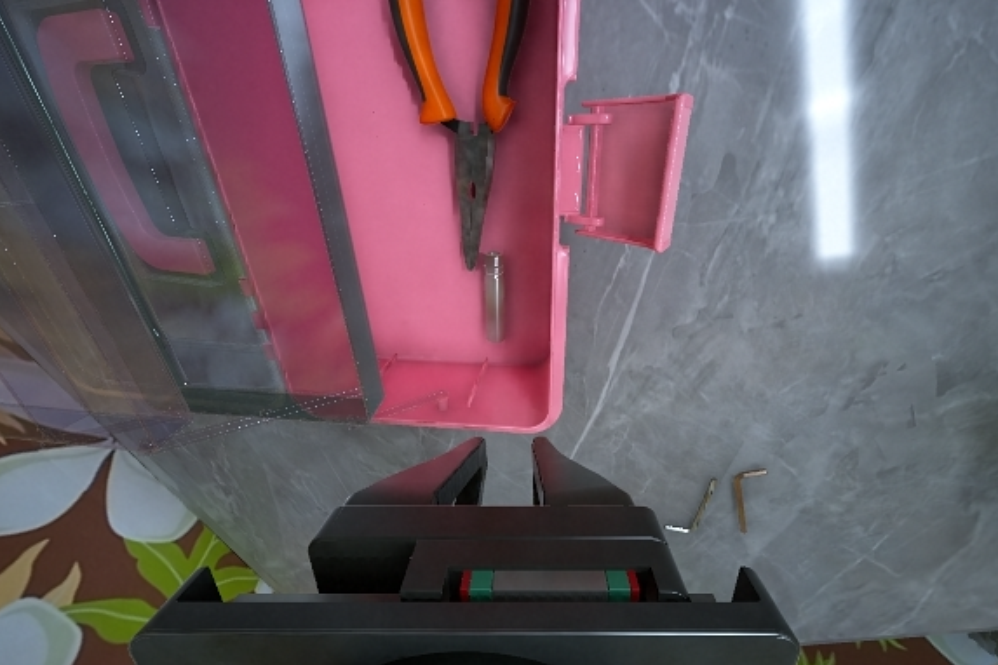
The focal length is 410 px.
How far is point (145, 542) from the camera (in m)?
0.402
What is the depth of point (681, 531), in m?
0.348
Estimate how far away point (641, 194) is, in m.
0.155
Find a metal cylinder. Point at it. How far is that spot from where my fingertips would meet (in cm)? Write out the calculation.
Where the fingertips would meet: at (506, 451), depth ~ 16.4 cm
Metal cylinder: at (492, 291), depth ~ 24.9 cm
Forward = object depth - fingertip depth = 24.9 - 16.4 = 8.5 cm
Right of the fingertips ~ -1.5 cm
Down from the fingertips ~ -8.1 cm
Total distance = sqrt(forward**2 + right**2 + down**2) = sqrt(8.5**2 + (-1.5)**2 + (-8.1)**2) = 11.8 cm
